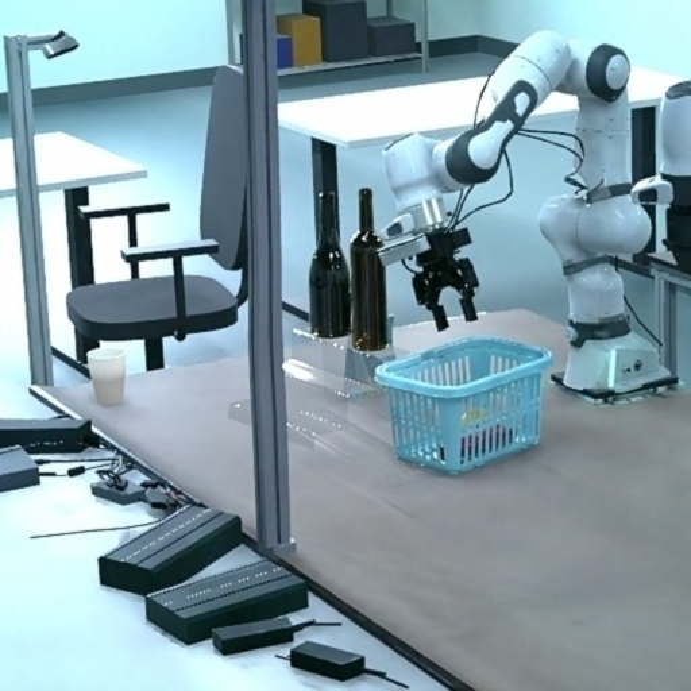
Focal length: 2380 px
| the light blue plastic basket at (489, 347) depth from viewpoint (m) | 4.7 |
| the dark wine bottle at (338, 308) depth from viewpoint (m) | 4.8 |
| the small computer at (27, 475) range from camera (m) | 4.5 |
